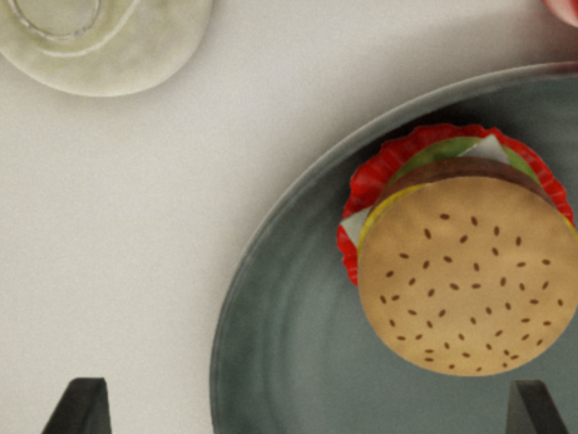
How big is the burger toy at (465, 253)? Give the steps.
Actual size ~ 8.1 cm
Endpoints: (410, 133), (518, 367)
Apparent size = sqrt((518 - 410)**2 + (367 - 133)**2) = 258 px
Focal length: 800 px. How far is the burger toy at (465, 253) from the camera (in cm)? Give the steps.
Distance from the camera = focal length * actual size / apparent size = 800 * 8.1 / 258 = 25.1 cm
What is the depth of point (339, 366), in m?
0.317
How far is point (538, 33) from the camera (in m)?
0.268
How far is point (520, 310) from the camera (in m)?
0.231
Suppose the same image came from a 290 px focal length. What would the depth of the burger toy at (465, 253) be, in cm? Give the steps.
Distance from the camera = focal length * actual size / apparent size = 290 * 8.1 / 258 = 9.1 cm
